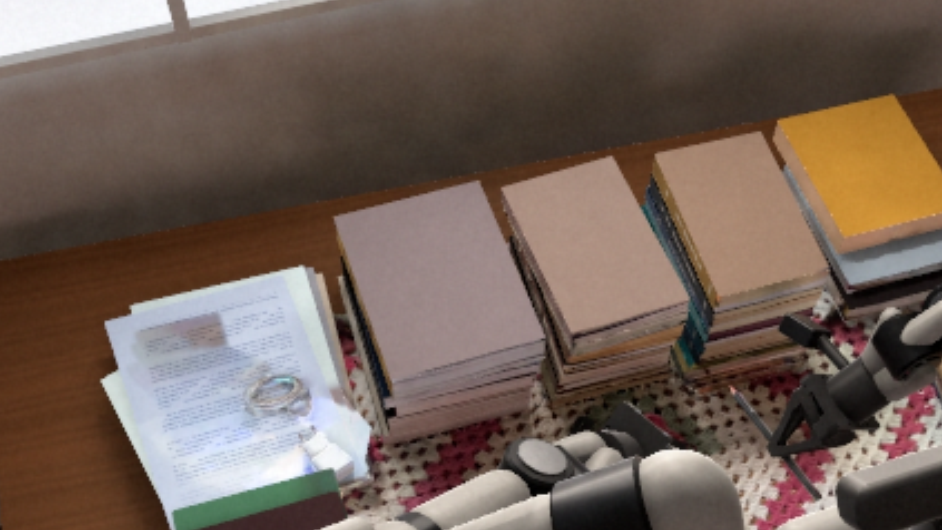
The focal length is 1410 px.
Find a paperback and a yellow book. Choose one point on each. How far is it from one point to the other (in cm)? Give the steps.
Paperback: at (602, 226), depth: about 158.8 cm
Yellow book: at (878, 156), depth: about 180.1 cm
Offset across the image: about 36.9 cm
Depth offset = 180.1 - 158.8 = 21.3 cm
Distance = sqrt(offset across the image^2 + depth offset^2) = sqrt(36.9^2 + 21.3^2) = 42.6 cm
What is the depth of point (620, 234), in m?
1.58
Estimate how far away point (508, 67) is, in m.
1.87
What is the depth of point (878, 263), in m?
1.75
